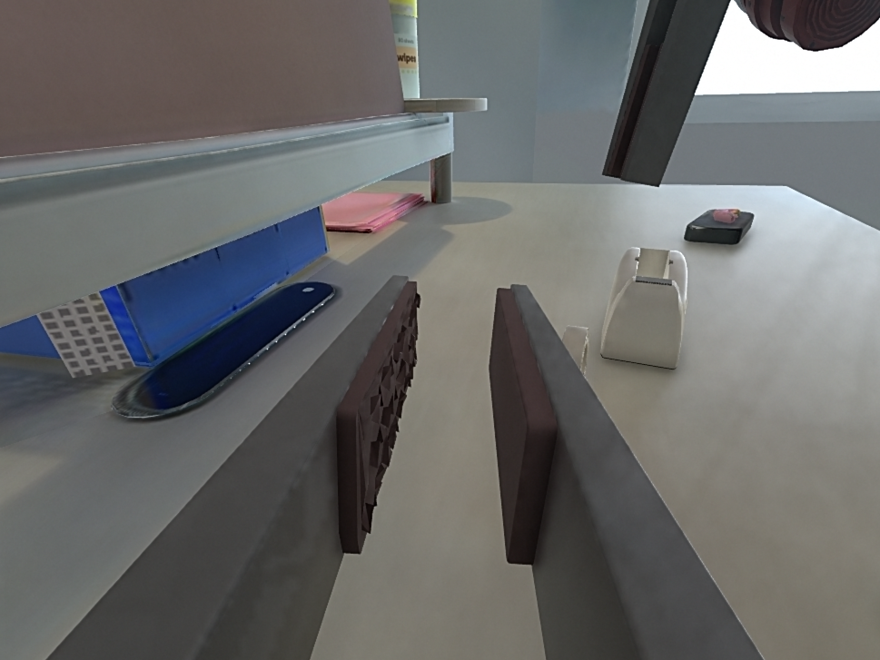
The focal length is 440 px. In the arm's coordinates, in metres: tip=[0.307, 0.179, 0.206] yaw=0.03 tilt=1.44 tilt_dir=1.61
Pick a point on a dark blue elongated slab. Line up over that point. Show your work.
Dark blue elongated slab: pixel (242, 334)
Going straight down, the gripper lands at: (467, 612)
Offset right in the image: about -0.173 m
Offset up in the image: about 0.205 m
Image right, in the arm's axes = (cos(yaw), sin(yaw)) = (cos(0.03), sin(0.03)) = (1.000, 0.030)
Image up, in the arm's axes = (-sin(yaw), cos(yaw)) = (-0.030, 1.000)
Move = offset right * image right + offset up * image up = -0.173 * (1.000, 0.030) + 0.205 * (-0.030, 1.000) = (-0.179, 0.200) m
Target = tip + move = (0.307, 0.179) + (-0.179, 0.200) = (0.128, 0.379) m
Length of the move = sqrt((-0.179)^2 + 0.200^2) = 0.268 m
Lined up to begin with (within 0.02 m)? 0.268 >= 0.02, so no
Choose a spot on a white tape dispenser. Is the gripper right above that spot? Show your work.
White tape dispenser: pixel (644, 272)
Going straight down, the gripper lands at: (467, 612)
Offset right in the image: about 0.143 m
Offset up in the image: about 0.256 m
Image right, in the arm's axes = (cos(yaw), sin(yaw)) = (cos(0.03), sin(0.03)) = (1.000, 0.030)
Image up, in the arm's axes = (-sin(yaw), cos(yaw)) = (-0.030, 1.000)
Move = offset right * image right + offset up * image up = 0.143 * (1.000, 0.030) + 0.256 * (-0.030, 1.000) = (0.135, 0.260) m
Target = tip + move = (0.307, 0.179) + (0.135, 0.260) = (0.442, 0.439) m
Length of the move = sqrt(0.135^2 + 0.260^2) = 0.293 m
Lined up (within 0.02 m)? 0.293 >= 0.02, so no
